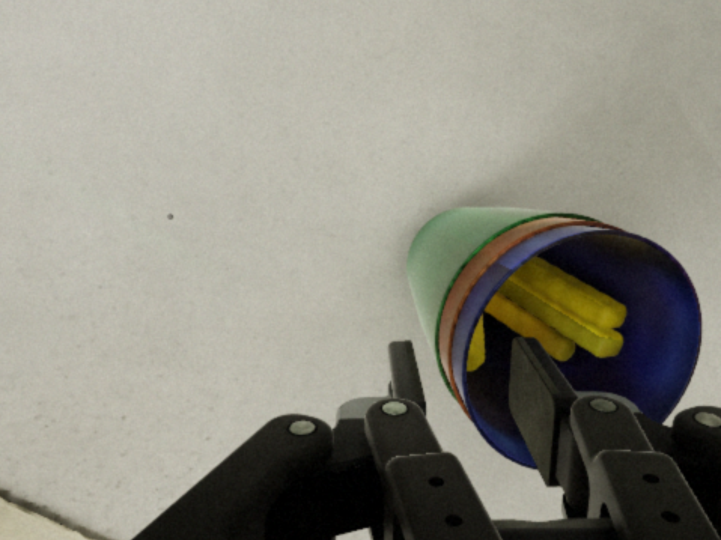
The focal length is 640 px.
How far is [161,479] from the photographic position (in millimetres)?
292

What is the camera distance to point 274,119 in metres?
0.26

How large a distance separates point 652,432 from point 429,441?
48 millimetres

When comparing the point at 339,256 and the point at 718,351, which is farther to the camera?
the point at 718,351

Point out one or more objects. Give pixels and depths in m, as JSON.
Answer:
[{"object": "yellow stick", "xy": [542, 309], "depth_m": 0.241}, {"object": "orange cup", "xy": [473, 270], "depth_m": 0.195}, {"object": "green cup", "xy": [428, 283], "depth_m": 0.227}]

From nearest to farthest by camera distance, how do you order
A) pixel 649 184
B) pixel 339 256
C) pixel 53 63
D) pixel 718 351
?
pixel 53 63, pixel 339 256, pixel 649 184, pixel 718 351

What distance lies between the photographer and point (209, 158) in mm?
256

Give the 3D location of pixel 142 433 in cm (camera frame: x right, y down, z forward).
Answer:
(-9.7, 7.3, 28.4)

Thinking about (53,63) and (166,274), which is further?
(166,274)

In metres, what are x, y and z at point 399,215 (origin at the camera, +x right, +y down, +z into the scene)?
(0.017, -0.024, 0.280)

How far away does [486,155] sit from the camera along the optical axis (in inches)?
11.03

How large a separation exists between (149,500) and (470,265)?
194mm

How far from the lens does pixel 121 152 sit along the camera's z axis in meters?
0.25

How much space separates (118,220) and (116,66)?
0.06 metres

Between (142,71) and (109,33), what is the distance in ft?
0.06

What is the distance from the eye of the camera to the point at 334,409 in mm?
300

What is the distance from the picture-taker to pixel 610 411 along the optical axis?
125mm

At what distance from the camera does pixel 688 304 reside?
196mm
